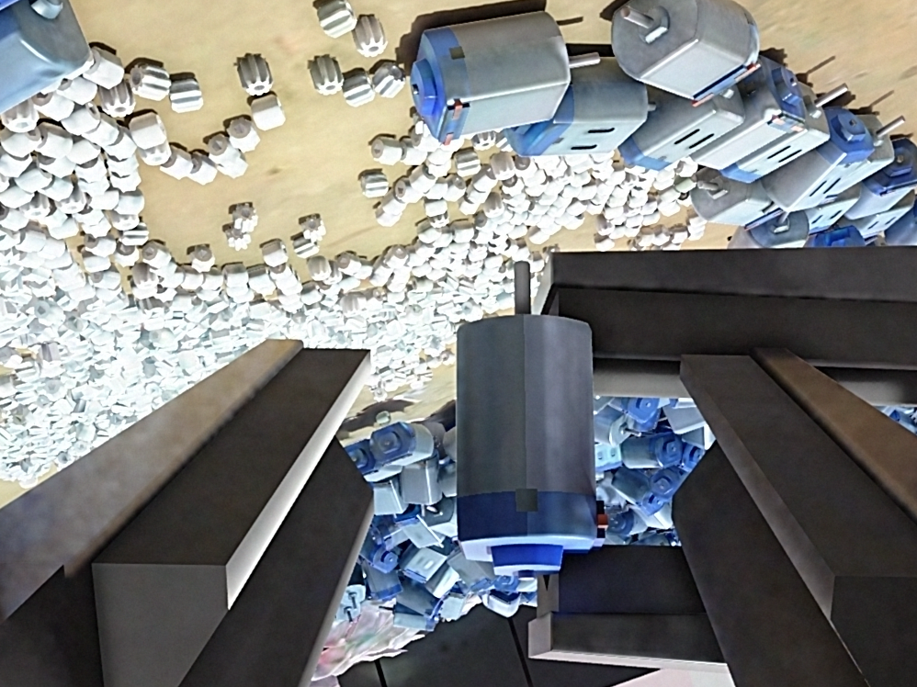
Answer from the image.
- need to line up on pixel (679, 253), how much each way
Give it in m.
- right by 0.018 m; up by 0.019 m
- Which way and how far, horizontally and vertically, to line the fingers up with pixel (226, 8)?
[A] left by 0.046 m; down by 0.051 m
[B] right by 0.046 m; up by 0.051 m
[C] left by 0.046 m; up by 0.051 m
[D] right by 0.046 m; down by 0.051 m
- [C] left by 0.046 m; up by 0.051 m
- What is the projected distance from the fingertips to pixel (679, 253) along the approach direction (m)?
- 0.012 m
- How far forward, along the gripper's axis, is pixel (226, 8) from the tips of the jaws?
[A] 0.013 m
[B] 0.006 m
[C] 0.028 m
[D] 0.062 m
- [D] 0.062 m
